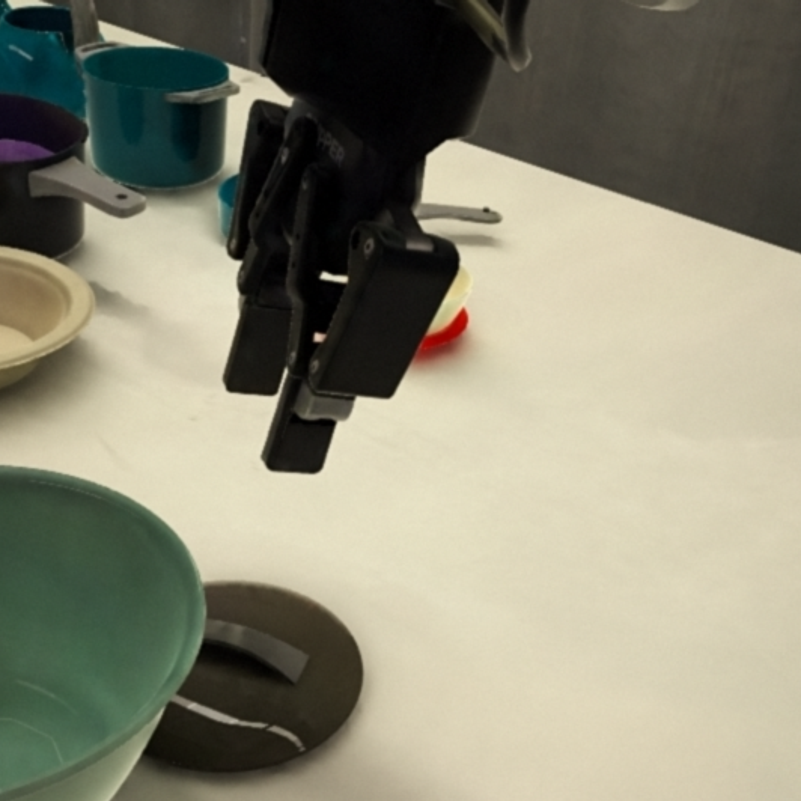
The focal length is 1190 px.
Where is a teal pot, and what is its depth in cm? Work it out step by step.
Pixel: (167, 134)
Edge pixels: (85, 109), (227, 125)
Size in pixels = sqrt((227 - 85)**2 + (125 - 109)**2) = 143 px
Actual size ~ 10.8 cm
Depth = focal length * actual size / size in pixels = 1190 * 10.8 / 143 = 89.9 cm
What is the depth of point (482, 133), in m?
1.33
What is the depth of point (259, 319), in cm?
44.5
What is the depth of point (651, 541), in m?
0.61
